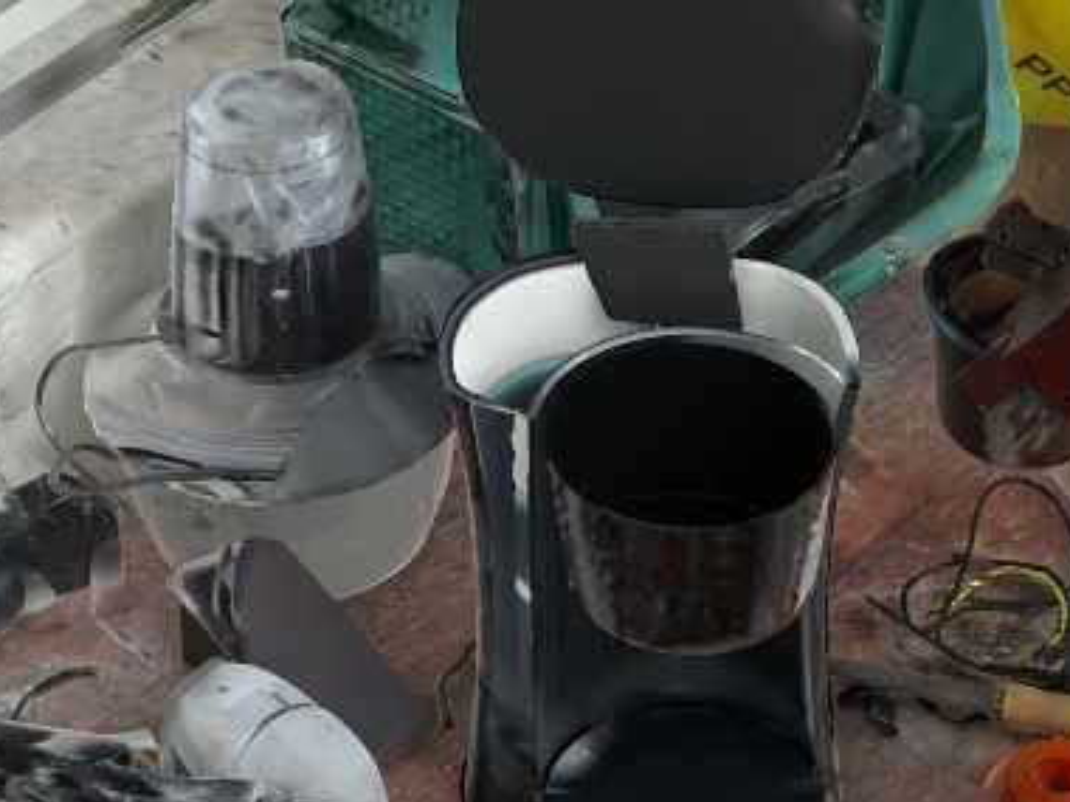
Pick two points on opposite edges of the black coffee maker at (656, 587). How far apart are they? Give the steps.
True size ≈ 16.1 cm
Edges: (475, 586), (827, 589)
Size in the image = √((827 - 475)² + (589 - 586)²) = 352 px
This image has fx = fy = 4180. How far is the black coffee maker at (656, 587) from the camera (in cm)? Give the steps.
Distance = focal length · true size / size in the image = 4180 · 16.1 / 352 = 191.2 cm
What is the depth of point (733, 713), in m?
2.012
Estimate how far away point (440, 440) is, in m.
2.079
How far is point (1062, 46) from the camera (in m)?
2.549
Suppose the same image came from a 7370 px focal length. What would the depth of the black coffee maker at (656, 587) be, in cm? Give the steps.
Distance = focal length · true size / size in the image = 7370 · 16.1 / 352 = 337.1 cm
